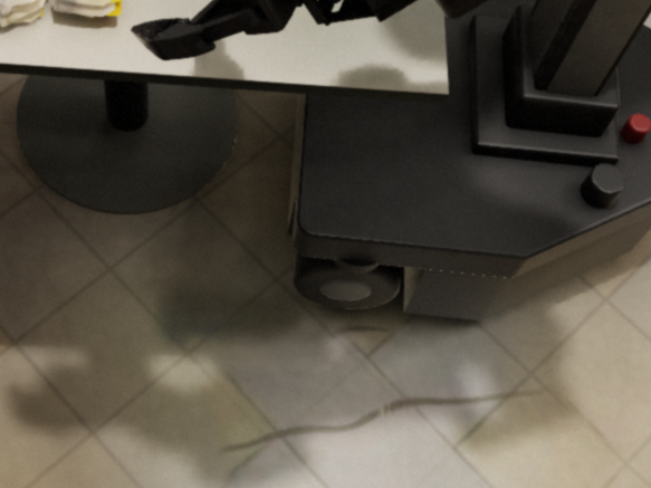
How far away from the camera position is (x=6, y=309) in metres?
1.746

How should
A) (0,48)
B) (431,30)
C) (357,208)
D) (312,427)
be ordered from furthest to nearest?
(312,427) > (357,208) > (431,30) > (0,48)

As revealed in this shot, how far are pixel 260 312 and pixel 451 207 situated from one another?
1.273 feet

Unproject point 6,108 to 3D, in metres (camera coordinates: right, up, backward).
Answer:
(-0.576, 0.244, -1.910)

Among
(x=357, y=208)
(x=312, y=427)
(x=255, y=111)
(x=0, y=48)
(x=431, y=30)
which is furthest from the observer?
(x=255, y=111)

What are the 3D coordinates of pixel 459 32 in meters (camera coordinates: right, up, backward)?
(0.215, 0.340, -1.760)

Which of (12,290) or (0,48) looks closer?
(0,48)

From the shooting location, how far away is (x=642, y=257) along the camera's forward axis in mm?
1948

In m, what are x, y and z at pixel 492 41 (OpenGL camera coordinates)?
(0.262, 0.318, -1.722)

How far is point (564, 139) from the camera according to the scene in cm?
165.8

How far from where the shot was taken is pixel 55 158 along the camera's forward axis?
1.866 meters

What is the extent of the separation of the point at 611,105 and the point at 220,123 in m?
0.691

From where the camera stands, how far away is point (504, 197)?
1.635m

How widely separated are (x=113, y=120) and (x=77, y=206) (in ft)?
0.551

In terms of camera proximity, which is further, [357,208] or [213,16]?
[357,208]

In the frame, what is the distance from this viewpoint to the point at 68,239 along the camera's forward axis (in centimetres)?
181.5

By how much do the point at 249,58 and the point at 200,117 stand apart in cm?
81.2

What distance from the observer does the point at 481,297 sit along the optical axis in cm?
173.7

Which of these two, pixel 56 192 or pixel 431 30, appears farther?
pixel 56 192

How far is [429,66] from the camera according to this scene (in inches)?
45.96

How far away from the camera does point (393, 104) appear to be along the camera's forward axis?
168.3 cm

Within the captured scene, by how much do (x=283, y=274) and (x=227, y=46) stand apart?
74.5cm

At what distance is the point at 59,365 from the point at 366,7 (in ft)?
3.264
